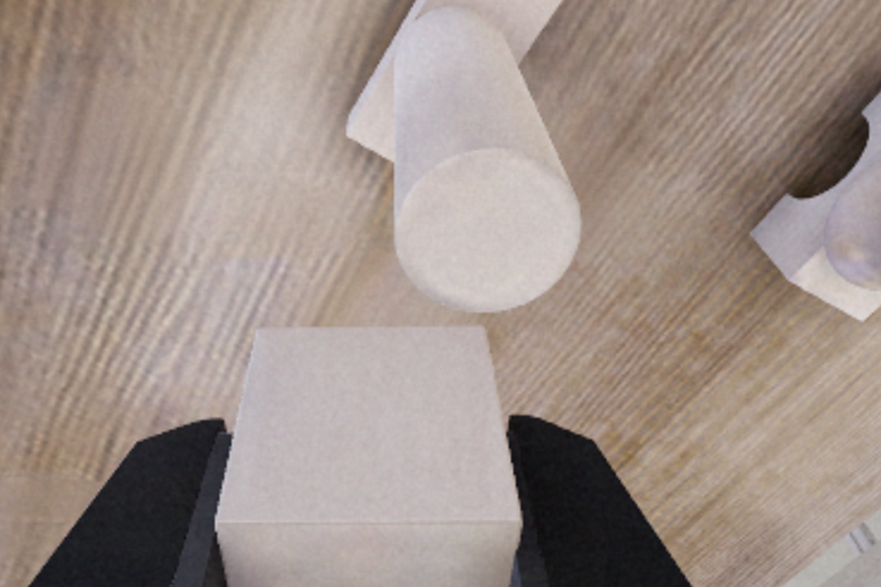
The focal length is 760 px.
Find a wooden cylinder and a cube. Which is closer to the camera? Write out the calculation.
Wooden cylinder: at (471, 144), depth ≈ 11.5 cm
Cube: at (354, 437), depth ≈ 8.0 cm
Comparison: 8.0 < 11.5
Closer to the camera: cube
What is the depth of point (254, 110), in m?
0.220
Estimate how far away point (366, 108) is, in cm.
20.3
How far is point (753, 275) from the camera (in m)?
0.249
